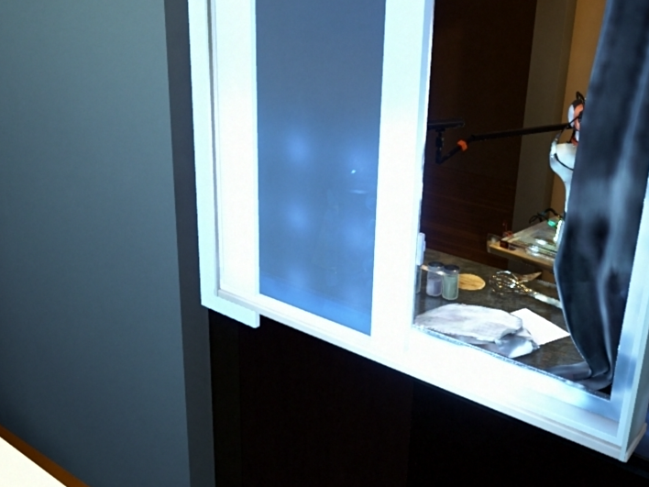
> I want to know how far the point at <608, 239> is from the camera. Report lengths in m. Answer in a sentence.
The distance from the camera to the point at <608, 239> is 1.47 metres.
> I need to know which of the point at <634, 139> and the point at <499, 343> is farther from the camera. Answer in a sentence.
Seen from the camera, of the point at <634, 139> and the point at <499, 343> the further one is the point at <499, 343>.
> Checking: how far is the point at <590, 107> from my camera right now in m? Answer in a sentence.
From the lens, the point at <590, 107> is about 1.37 metres away.
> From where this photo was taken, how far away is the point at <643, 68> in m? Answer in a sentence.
The camera sees the point at <643, 68> at a depth of 1.32 metres.
